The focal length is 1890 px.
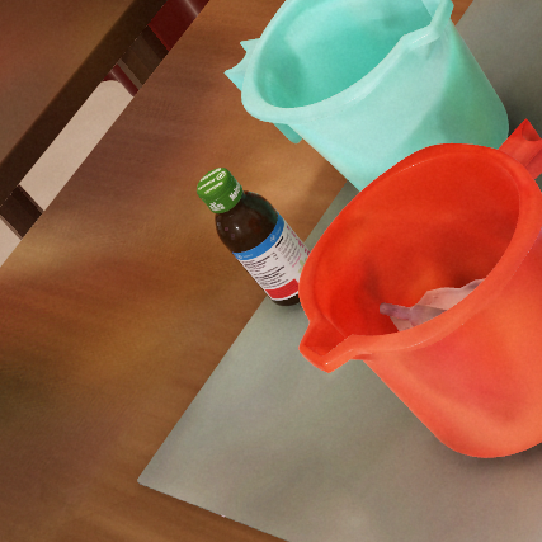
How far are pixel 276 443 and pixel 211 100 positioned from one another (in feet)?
1.142

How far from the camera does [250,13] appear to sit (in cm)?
135.8

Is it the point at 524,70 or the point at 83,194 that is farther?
the point at 83,194

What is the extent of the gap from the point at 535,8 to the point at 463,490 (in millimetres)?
365

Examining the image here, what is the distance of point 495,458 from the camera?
941mm

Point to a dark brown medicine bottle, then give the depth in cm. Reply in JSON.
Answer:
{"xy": [264, 236], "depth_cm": 107.1}

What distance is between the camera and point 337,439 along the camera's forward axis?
3.325 feet

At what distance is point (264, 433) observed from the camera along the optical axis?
3.441 ft

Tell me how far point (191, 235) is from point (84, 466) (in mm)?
179

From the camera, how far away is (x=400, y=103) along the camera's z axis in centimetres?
102.2

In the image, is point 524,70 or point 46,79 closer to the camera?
point 524,70

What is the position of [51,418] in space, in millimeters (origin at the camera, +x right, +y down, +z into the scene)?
(-136, 91, 1171)

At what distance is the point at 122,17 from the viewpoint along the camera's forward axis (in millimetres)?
1550

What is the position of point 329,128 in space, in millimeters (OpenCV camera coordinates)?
(32, -78, 1032)

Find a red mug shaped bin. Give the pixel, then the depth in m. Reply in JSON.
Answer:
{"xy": [461, 204], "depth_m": 0.947}

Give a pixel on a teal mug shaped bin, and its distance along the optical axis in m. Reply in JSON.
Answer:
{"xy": [392, 62], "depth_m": 0.998}

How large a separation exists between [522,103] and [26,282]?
0.375 metres

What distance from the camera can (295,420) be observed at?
41.02 inches

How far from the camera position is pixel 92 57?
1.537m

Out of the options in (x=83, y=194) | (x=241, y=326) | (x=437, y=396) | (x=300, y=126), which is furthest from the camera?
(x=83, y=194)
